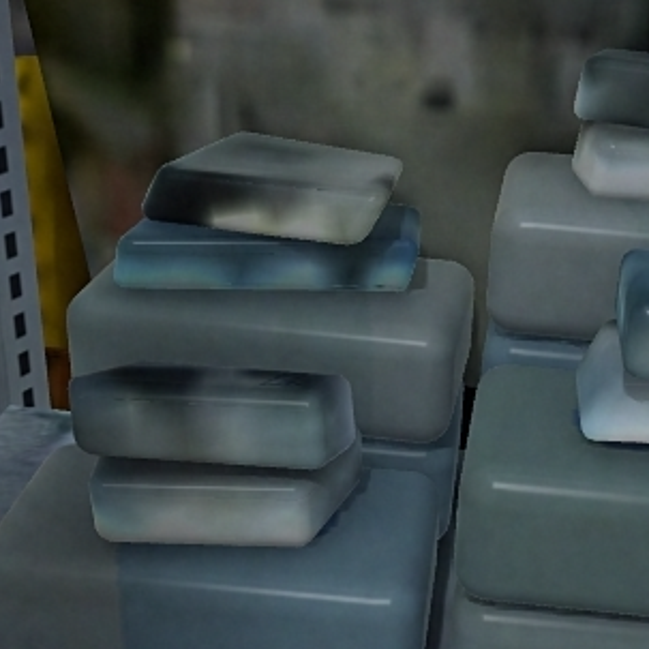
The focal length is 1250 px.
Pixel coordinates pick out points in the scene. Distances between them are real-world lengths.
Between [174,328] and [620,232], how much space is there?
179 millimetres

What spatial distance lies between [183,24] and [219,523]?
9.42 inches

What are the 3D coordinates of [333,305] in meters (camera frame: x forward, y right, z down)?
(0.513, 0.004, -0.008)

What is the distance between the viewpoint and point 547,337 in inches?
19.22

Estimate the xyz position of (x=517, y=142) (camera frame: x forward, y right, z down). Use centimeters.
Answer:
(54.9, 8.4, -7.9)

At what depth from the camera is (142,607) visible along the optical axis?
0.432 meters

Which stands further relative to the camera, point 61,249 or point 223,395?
point 61,249

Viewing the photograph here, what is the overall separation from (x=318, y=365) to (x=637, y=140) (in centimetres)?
15.1

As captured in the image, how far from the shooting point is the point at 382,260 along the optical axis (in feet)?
1.679

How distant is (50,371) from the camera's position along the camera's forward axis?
0.761 m

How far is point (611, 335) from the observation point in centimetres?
42.2

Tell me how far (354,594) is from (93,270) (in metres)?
0.271

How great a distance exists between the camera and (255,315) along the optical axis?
505mm

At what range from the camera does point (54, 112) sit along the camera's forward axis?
1.991 feet

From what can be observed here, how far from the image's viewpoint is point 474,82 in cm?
54.4

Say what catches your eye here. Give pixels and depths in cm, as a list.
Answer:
- large rounded rectangular block (159,596): 43.0 cm
